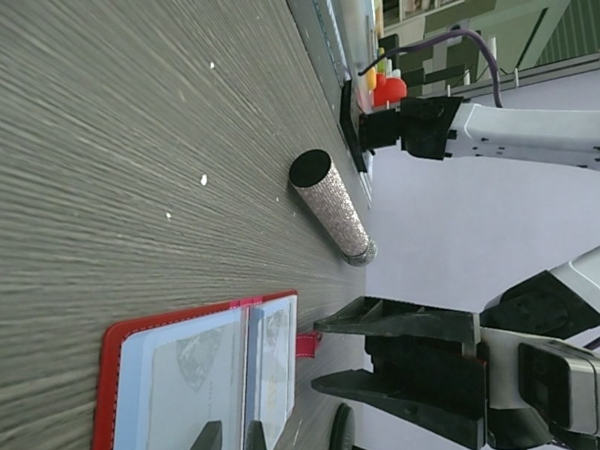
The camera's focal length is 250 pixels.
the glittery cylinder at 320,183 camera range - 7.9 in.
the surface at 9,286 vs the surface at 582,63 nearer - The surface at 9,286.
estimated depth of the surface at 273,122 - 7.7 in.
the surface at 21,228 distance to camera - 2.2 in.
